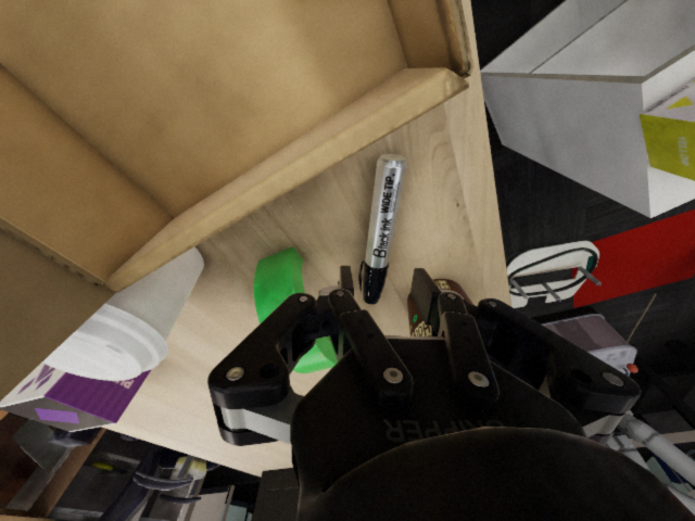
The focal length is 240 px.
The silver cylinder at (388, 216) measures 0.019 m across.
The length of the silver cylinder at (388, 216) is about 0.090 m.
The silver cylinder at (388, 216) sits 0.181 m from the camera.
